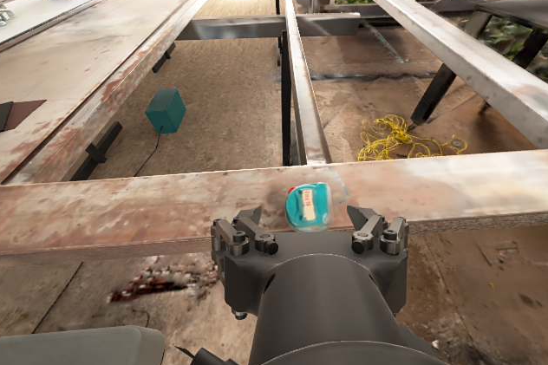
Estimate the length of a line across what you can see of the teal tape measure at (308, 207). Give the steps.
Actual span ≈ 5.5 cm
Edges: (285, 207), (332, 207)
Span in pixels = 332 - 285 = 47 px
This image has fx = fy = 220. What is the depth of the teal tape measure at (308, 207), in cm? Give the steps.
Depth = focal length * actual span / span in pixels = 220 * 5.5 / 47 = 25.7 cm
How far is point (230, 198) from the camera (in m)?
0.301
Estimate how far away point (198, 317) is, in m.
1.002
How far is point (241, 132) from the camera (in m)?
1.846
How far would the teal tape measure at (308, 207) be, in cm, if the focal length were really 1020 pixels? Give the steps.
Depth = focal length * actual span / span in pixels = 1020 * 5.5 / 47 = 119.4 cm
